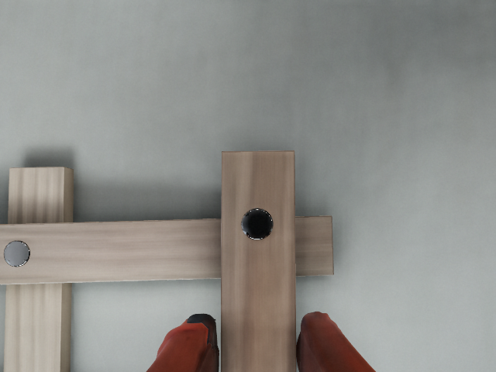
Query: I need the approach-axis distance from the fingertips to the wooden stick near x=111, y=261. Use a full sentence.
Result: Looking down the gripper's axis, the fingertips are behind the wooden stick near x=111, y=261 by 2.6 cm.
Query: Say whether I should move up or down, in my camera's view, to point at the wooden stick near x=111, y=261. Use a full sentence.
Result: To aim directly at the wooden stick near x=111, y=261, the end effector must shift, in its own camera frame, up.
Query: For alignment with the wooden stick near x=111, y=261, would you move the gripper left or right? Use a full sentence.
Result: Aligning the TCP with the wooden stick near x=111, y=261 requires a shift to the left.
